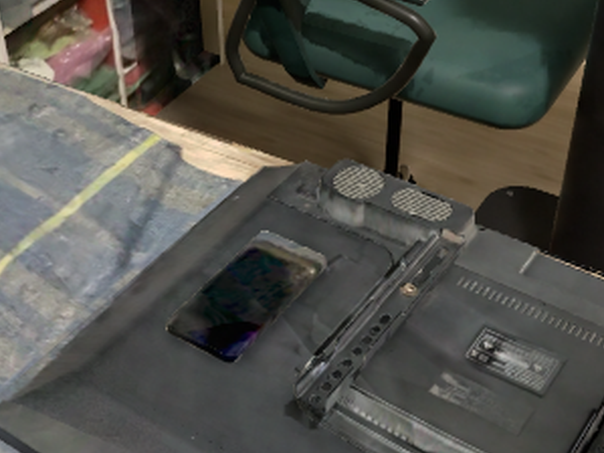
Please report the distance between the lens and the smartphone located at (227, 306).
Maybe 96.1 cm.

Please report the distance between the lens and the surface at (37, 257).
Maybe 109.8 cm.

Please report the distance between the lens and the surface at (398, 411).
Maybe 84.1 cm.

